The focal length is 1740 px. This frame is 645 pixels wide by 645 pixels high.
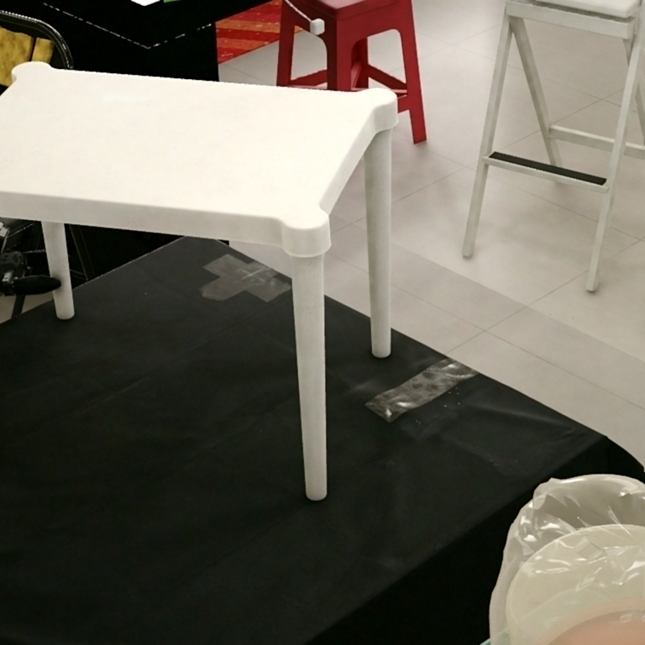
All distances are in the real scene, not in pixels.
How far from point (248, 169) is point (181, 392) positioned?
46.9cm

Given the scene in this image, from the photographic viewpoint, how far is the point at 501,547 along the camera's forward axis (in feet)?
7.801

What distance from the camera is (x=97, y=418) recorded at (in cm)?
256.5

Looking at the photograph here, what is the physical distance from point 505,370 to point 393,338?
132.8 cm

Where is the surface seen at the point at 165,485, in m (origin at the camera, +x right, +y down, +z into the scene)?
(-0.218, 0.226, 2.421)

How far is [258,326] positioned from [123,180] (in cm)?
55.9

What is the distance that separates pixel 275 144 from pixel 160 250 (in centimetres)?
69.4

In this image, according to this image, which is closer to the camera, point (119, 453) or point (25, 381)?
point (119, 453)

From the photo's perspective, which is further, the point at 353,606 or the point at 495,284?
the point at 495,284

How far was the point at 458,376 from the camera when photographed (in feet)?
8.581

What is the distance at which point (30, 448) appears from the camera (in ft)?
8.231

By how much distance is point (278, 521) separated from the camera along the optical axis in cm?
234.3

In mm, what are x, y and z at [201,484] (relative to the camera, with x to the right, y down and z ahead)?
(-169, 225, 2420)

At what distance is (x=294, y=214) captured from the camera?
2167mm

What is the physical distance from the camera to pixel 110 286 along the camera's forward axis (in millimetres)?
2890

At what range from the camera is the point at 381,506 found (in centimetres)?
235.5

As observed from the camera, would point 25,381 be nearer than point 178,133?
No
